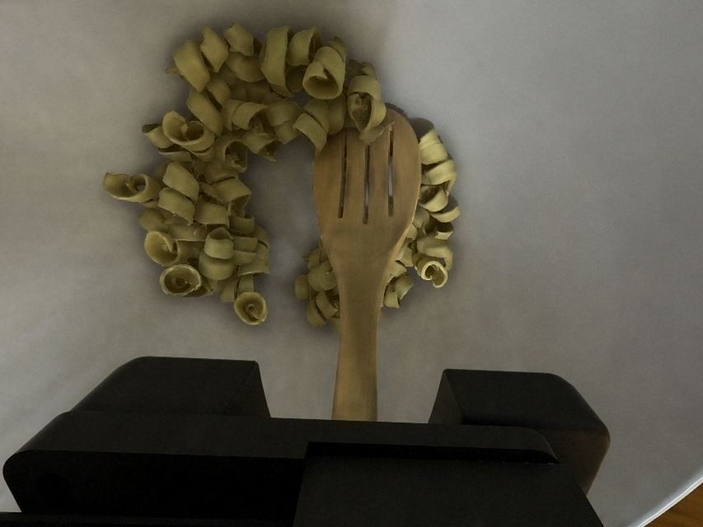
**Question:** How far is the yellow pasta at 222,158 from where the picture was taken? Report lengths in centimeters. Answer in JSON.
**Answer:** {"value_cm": 19.1}

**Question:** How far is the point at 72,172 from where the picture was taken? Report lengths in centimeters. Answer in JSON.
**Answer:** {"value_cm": 16.2}

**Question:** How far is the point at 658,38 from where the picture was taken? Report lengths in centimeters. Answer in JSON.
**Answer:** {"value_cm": 7.6}

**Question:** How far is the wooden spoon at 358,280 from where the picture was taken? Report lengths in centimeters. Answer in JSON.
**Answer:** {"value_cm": 15.7}

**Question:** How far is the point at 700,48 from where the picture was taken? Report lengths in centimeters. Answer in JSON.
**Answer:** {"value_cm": 6.9}

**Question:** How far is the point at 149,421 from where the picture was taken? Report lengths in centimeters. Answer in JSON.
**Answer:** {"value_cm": 3.8}

